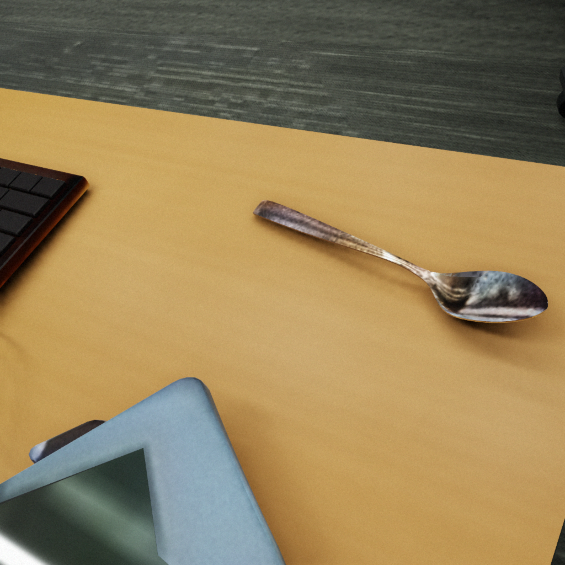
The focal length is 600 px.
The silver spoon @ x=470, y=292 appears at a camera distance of 33 centimeters.
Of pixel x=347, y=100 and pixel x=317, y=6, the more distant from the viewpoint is pixel x=317, y=6.
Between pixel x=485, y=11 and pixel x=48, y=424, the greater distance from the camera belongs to pixel x=485, y=11.
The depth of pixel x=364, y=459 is 30 centimeters.
